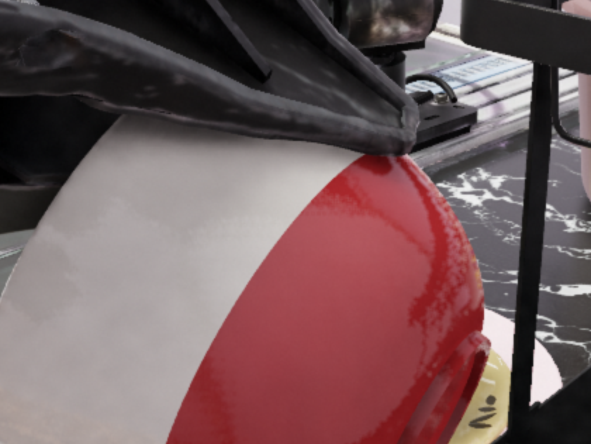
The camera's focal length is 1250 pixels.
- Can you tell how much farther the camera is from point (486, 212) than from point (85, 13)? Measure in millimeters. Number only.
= 624
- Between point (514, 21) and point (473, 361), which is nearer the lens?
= point (473, 361)
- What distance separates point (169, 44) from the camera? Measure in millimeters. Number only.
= 239
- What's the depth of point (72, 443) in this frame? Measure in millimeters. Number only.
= 238
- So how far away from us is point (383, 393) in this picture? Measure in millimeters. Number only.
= 234
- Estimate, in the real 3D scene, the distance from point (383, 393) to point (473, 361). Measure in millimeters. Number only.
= 43
